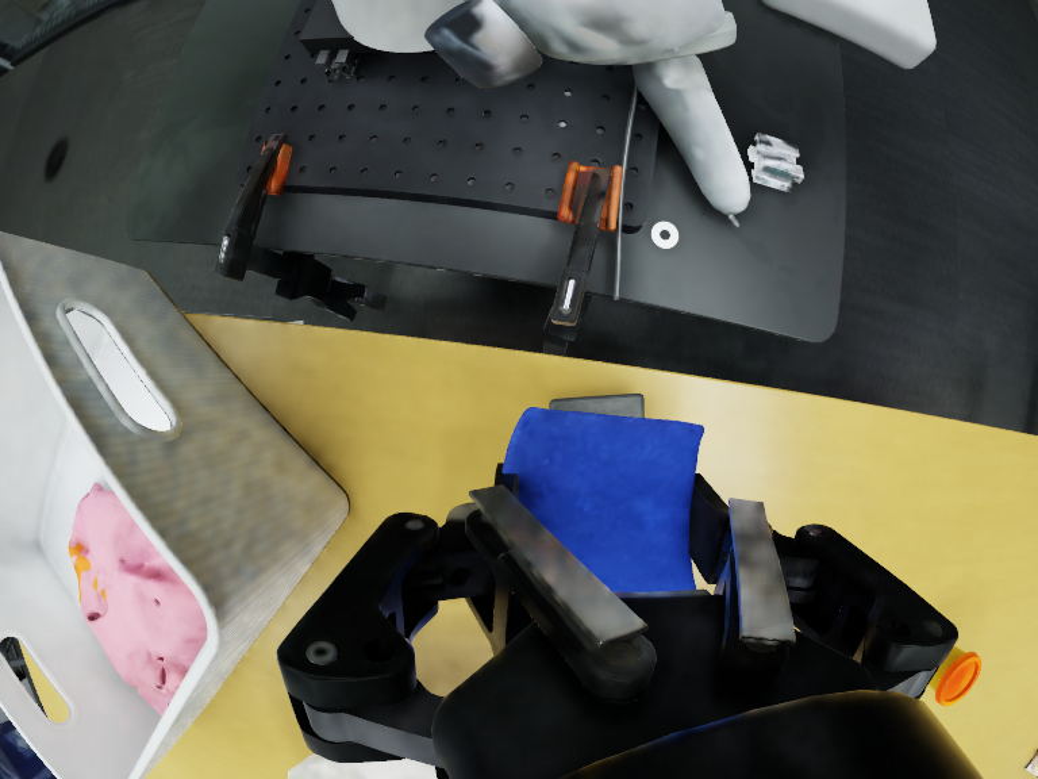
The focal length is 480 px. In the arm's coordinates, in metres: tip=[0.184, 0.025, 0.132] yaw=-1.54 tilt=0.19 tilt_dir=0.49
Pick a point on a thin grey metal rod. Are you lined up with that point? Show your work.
Thin grey metal rod: at (633, 103)
Going straight down, the gripper lands at: (584, 447)
Offset right in the image ~ 0.025 m
Offset up in the image ~ 0.218 m
Image right, in the arm's axes = (cos(yaw), sin(yaw)) = (cos(-1.54), sin(-1.54)) = (0.031, -1.000)
Image up, in the arm's axes = (-sin(yaw), cos(yaw)) = (1.000, 0.031)
Move = offset right * image right + offset up * image up = 0.025 * (0.031, -1.000) + 0.218 * (1.000, 0.031) = (0.219, -0.018) m
Goal = tip + move = (0.184, 0.025) + (0.219, -0.018) = (0.403, 0.007) m
Distance to move = sqrt(0.219**2 + (-0.018)**2) = 0.220 m
Lined up (within 0.02 m)? 0.220 >= 0.02, so no
